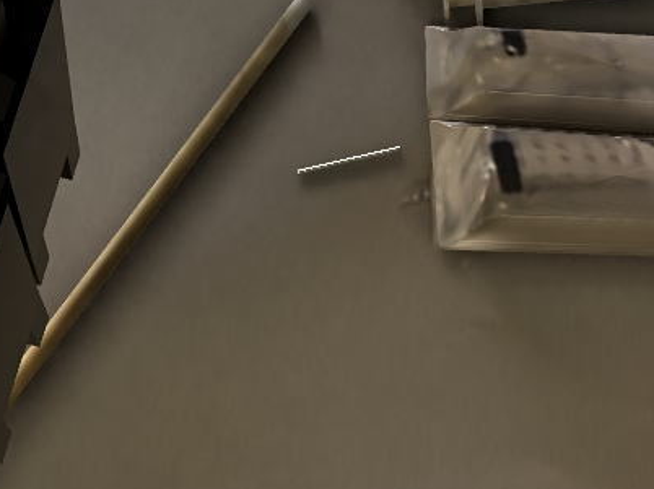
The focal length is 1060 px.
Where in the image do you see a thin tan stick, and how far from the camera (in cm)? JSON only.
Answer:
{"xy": [226, 104], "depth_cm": 34.4}

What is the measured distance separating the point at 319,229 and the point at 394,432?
0.068m

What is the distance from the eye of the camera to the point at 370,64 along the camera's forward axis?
349 mm

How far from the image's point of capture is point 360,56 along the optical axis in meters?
0.350

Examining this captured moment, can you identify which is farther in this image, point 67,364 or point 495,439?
point 67,364

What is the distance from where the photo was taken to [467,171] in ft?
1.053

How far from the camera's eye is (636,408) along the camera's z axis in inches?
11.48

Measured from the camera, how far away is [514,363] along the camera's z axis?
0.302 meters

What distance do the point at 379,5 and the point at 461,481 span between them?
6.35 inches

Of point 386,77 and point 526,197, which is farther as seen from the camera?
point 386,77

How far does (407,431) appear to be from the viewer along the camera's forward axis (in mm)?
299

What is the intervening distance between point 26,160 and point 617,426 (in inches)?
7.51

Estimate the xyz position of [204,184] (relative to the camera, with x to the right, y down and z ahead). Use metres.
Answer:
(-0.039, -0.019, 0.340)

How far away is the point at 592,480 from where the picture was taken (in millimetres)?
286

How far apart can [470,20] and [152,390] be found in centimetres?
15.7

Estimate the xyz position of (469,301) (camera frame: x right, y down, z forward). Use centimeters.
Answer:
(4.2, 1.7, 31.2)

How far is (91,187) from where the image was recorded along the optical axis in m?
0.346

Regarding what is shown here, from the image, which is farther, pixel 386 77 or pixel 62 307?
pixel 386 77
